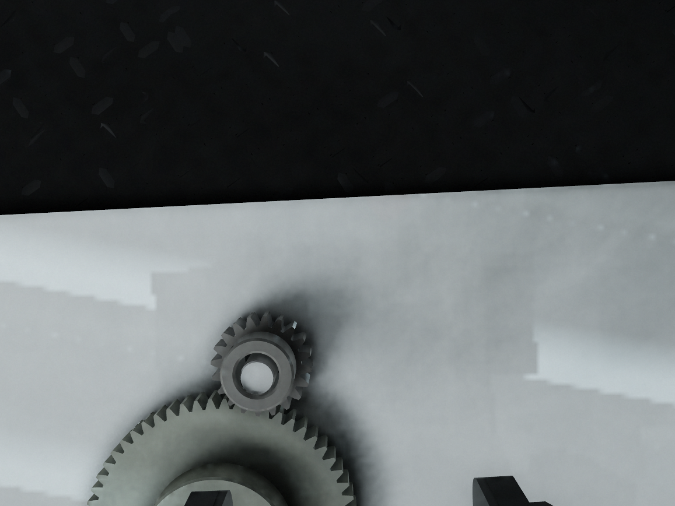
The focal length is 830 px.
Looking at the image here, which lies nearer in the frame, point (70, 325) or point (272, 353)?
point (272, 353)

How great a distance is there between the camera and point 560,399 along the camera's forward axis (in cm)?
19.8

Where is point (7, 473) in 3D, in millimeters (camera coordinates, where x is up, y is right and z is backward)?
(-53, -79, -199)

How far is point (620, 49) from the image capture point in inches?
7.83

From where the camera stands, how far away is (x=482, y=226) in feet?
0.644

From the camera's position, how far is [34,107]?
7.89 inches

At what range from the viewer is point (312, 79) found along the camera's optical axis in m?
0.199

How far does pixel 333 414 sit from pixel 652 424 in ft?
0.249

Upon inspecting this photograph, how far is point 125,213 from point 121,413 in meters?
0.048

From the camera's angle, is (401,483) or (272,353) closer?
(272,353)

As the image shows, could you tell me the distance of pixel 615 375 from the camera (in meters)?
0.198

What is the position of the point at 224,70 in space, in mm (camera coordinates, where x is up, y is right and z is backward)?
(44, -27, -199)

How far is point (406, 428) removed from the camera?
0.651ft

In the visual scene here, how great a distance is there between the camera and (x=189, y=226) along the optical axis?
0.643 feet

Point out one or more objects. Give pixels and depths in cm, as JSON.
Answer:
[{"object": "small grey gear", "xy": [242, 345], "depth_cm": 17.7}]

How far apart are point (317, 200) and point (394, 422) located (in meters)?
0.056

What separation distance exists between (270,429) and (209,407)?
0.015 m
